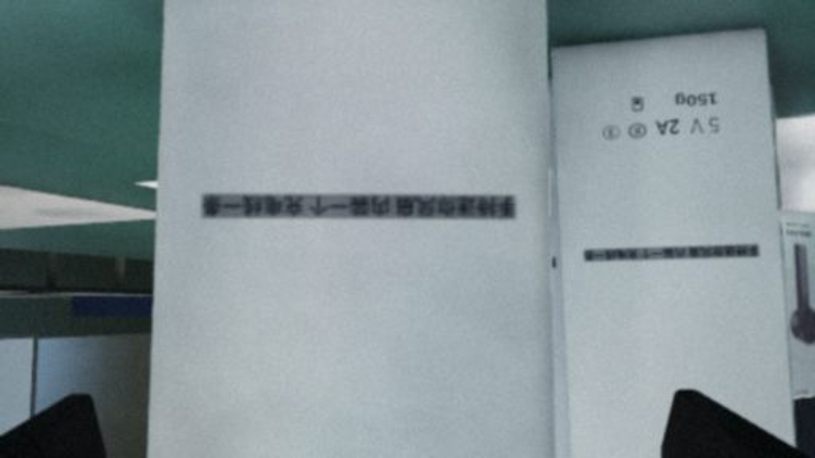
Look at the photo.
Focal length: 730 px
Given the gripper's current pointing direction, how far ahead of the fingertips is pixel (698, 99), in metres? Leave out the unit. 0.149
How far are the tips of the gripper jaws from pixel (659, 75), in metres? Leave out the unit. 0.184
What's the remaining forward stroke to pixel (616, 96), in metres? Leave out the unit. 0.158
Shift needed to aim at pixel (698, 99), excluding any forward motion, in metres? right by 0.106, then up by 0.001
You're trying to reach pixel (616, 96). Move left or right? right
